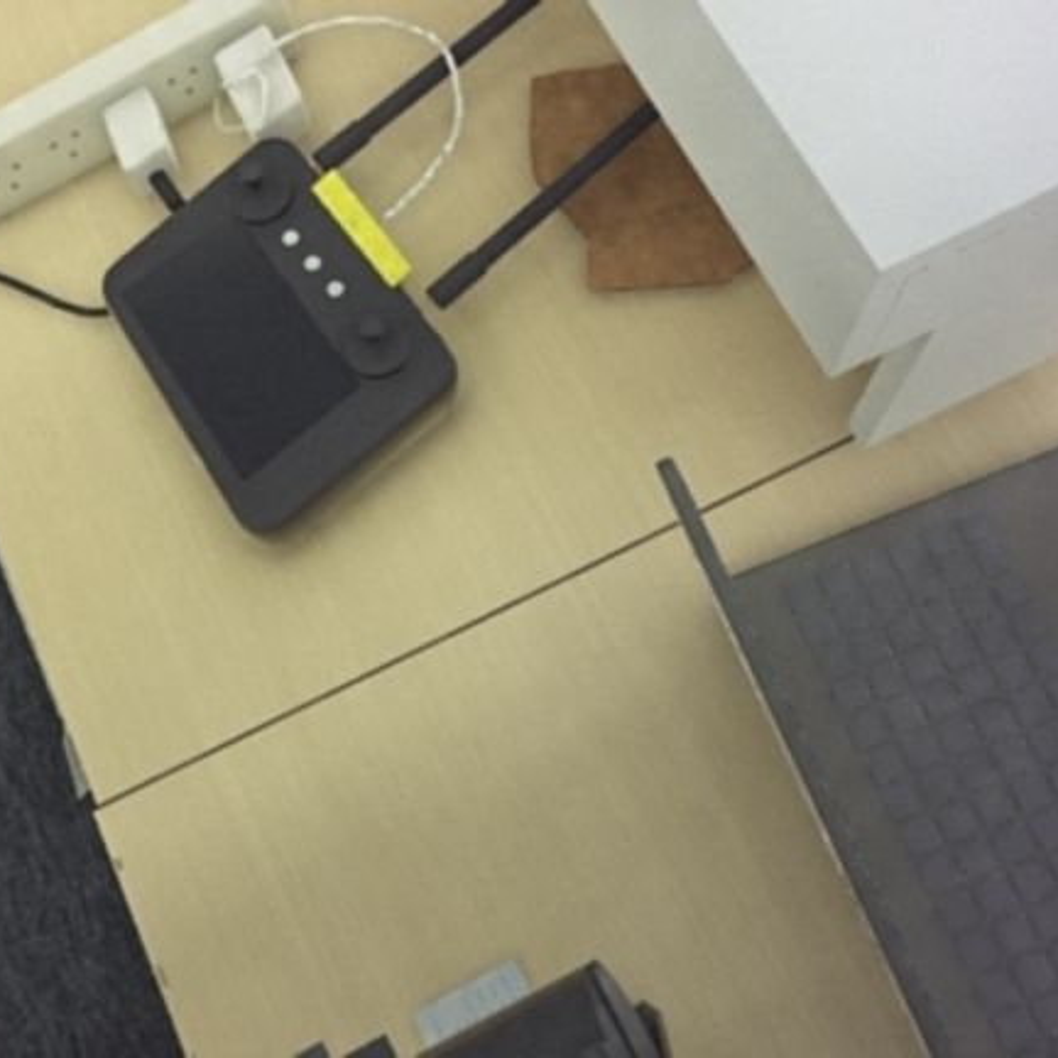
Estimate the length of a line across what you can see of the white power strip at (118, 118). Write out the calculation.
Real size ≈ 8.0 cm
Opposite edges: (95, 55), (146, 195)
Size in the image = √((146 - 95)² + (195 - 55)²) = 149 px
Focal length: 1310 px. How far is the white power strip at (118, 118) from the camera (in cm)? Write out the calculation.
Distance = focal length × real size / size in the image = 1310 × 8.0 / 149 = 70.3 cm
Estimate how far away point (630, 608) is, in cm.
66.5
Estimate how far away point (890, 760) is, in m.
0.614
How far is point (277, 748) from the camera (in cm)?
66.1
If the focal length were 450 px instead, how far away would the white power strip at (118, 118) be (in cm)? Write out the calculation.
Distance = focal length × real size / size in the image = 450 × 8.0 / 149 = 24.2 cm
